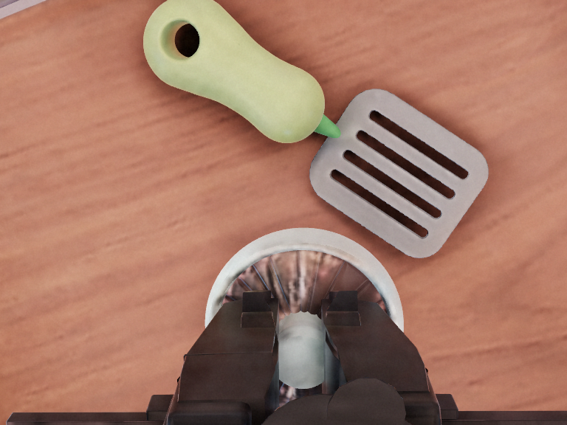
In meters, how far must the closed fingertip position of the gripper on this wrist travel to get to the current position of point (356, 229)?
0.048

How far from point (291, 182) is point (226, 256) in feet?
0.089

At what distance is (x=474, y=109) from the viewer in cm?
20.8

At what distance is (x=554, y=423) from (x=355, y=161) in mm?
95

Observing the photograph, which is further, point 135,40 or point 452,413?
point 135,40

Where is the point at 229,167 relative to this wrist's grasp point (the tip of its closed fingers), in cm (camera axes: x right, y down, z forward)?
(-1.8, -4.1, 3.6)

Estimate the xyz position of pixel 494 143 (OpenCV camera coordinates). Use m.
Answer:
(0.055, -0.018, 0.209)

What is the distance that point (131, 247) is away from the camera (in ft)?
0.717

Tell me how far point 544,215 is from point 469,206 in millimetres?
20

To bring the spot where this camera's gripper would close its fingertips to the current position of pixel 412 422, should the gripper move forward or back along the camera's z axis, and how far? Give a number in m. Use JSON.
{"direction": "back", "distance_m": 0.054}

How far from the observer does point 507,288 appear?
21.7 cm

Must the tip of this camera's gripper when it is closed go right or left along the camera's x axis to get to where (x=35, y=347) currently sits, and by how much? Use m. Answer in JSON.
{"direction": "left", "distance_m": 0.073}

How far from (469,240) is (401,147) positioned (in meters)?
0.033

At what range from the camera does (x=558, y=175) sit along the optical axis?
0.210 metres

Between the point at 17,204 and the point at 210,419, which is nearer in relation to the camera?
the point at 210,419

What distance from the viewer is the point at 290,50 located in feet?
0.676

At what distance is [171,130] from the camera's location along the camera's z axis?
0.694ft

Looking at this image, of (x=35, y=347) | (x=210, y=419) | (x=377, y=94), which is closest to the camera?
(x=210, y=419)

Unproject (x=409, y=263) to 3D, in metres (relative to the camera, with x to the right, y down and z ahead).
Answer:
(0.034, 0.014, 0.217)

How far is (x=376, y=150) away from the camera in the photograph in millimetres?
211

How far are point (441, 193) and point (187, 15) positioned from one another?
81mm

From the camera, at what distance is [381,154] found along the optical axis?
20.7cm

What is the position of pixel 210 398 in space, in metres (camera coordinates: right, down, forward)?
(-0.012, 0.030, 0.129)

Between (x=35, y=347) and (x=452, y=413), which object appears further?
(x=35, y=347)

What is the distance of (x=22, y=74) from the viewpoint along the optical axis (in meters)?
0.210

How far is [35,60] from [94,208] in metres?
0.041

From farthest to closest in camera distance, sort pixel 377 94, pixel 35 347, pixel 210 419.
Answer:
pixel 35 347, pixel 377 94, pixel 210 419
